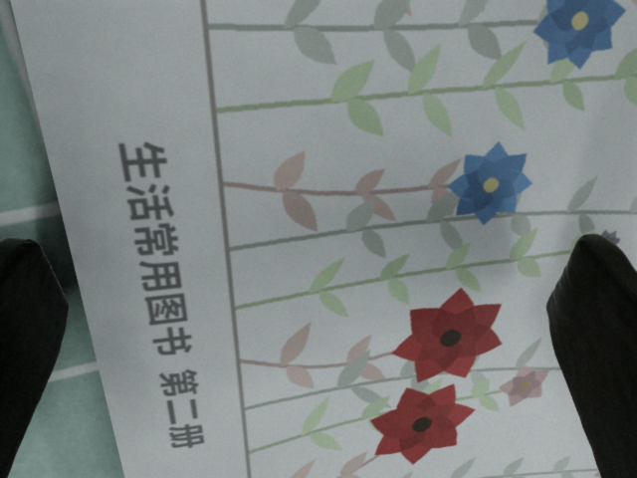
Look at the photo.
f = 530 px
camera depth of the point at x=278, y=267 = 102 mm
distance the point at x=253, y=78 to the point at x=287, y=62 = 6 mm
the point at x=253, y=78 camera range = 87 mm
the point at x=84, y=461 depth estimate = 133 mm
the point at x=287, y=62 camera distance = 87 mm
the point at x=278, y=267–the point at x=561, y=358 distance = 59 mm
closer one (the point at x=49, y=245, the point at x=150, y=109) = the point at x=150, y=109
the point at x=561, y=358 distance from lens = 104 mm
